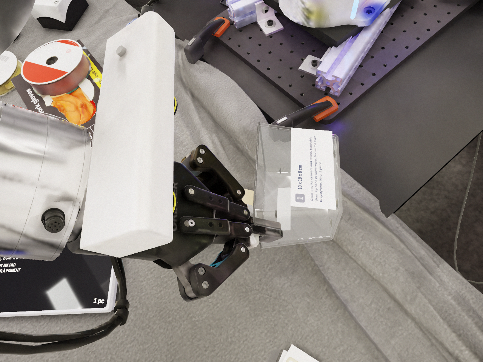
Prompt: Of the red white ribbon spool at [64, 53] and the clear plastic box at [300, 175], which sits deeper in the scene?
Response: The red white ribbon spool.

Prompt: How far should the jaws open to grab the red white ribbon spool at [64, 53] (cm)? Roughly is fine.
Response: Roughly 9 cm.

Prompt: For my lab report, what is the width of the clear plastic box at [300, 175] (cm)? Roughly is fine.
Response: Roughly 8 cm.

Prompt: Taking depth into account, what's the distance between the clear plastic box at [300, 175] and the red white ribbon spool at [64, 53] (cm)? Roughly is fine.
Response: Roughly 45 cm.

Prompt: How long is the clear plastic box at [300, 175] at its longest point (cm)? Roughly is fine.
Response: Roughly 12 cm.

